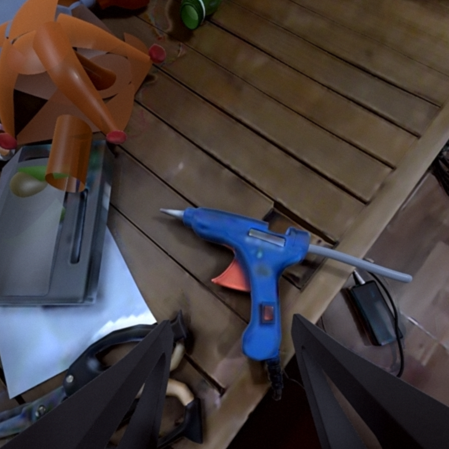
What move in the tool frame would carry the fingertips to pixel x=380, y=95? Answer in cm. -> 17.5cm to the right; 12.9cm up; 21.1cm forward
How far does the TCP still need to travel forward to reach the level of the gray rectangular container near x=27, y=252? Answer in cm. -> 7.1cm
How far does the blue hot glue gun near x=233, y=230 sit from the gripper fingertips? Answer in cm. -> 7.7cm
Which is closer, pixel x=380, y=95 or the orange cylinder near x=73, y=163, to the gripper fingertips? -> the orange cylinder near x=73, y=163
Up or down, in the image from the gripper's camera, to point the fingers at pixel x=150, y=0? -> up
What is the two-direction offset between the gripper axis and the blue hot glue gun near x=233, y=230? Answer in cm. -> 0.4cm to the right; 2.3cm up
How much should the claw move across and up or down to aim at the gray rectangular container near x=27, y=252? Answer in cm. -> 15.4cm to the left; 0.8cm up
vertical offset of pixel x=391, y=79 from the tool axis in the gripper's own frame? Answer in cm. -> 14.7cm up
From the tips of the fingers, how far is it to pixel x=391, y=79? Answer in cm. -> 33.3cm
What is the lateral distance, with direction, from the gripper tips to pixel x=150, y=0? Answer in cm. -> 9.8cm to the left
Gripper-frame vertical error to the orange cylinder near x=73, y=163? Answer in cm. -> 6.8cm up
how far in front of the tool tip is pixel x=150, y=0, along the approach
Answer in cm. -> 34.6cm
